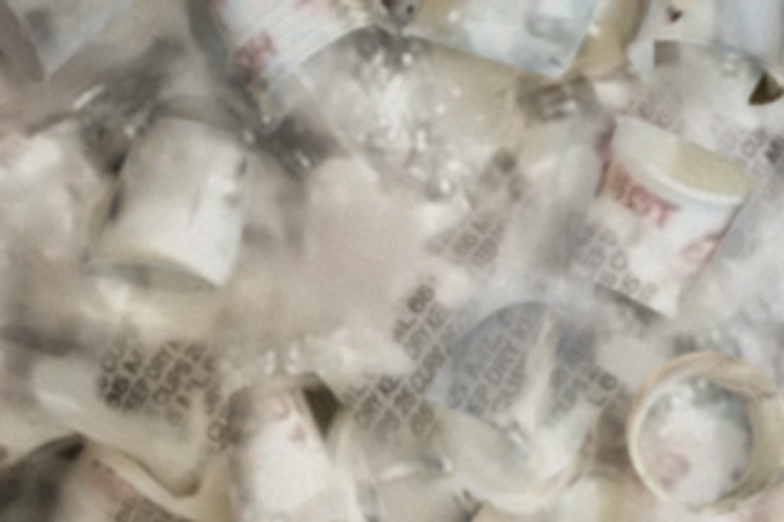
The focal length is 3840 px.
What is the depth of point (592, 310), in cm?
130.9
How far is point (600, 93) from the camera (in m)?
1.314
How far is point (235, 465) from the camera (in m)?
1.251
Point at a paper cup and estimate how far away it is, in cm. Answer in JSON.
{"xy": [660, 236], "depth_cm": 127.7}
